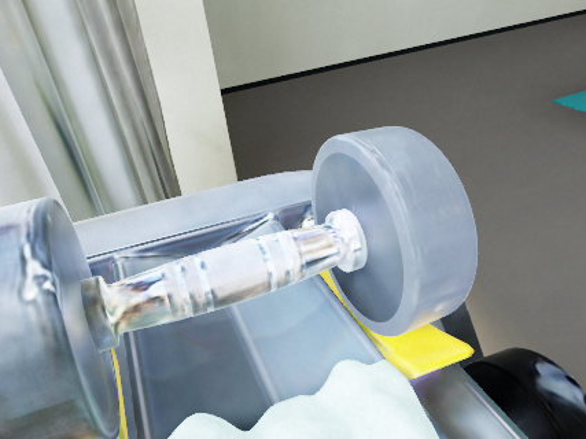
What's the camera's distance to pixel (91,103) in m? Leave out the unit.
0.644

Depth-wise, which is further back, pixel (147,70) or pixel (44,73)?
pixel (147,70)

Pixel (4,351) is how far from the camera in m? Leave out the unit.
0.164

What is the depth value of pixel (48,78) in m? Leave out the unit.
0.643

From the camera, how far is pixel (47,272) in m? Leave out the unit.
0.175

